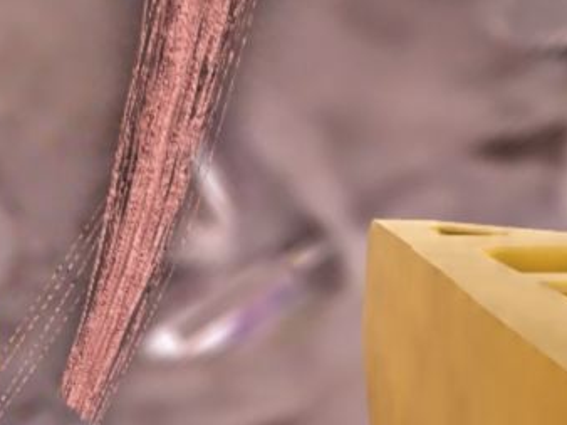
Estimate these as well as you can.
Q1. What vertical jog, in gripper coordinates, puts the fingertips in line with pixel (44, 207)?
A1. 3.4cm down.

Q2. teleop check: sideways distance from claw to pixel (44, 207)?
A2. 3.5cm to the left.

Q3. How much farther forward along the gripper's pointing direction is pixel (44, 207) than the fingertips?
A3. ~7.7cm.

